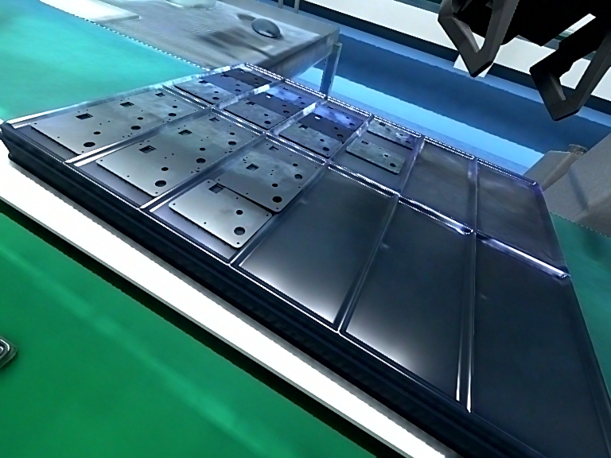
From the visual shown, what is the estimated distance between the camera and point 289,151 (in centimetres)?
27.6

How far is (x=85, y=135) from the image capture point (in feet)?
0.732

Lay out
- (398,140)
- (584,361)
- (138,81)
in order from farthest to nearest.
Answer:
(138,81), (398,140), (584,361)

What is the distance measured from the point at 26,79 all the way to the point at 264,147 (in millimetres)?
373

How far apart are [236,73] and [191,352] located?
0.407 m

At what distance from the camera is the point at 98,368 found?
0.157 metres

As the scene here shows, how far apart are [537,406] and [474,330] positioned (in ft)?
0.158

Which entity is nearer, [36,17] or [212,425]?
[212,425]

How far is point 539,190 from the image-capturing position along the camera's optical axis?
1.062 ft

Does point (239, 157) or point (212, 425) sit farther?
point (239, 157)

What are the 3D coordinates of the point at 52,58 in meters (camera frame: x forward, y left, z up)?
(0.384, 0.403, 0.272)

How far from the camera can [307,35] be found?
28.86 inches

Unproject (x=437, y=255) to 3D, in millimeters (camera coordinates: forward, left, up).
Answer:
(213, -116, -24)

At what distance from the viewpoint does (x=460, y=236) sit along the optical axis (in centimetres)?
23.6

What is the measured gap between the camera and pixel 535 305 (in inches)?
7.74

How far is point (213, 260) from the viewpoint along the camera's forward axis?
6.46 inches

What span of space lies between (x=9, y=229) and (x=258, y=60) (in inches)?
21.11
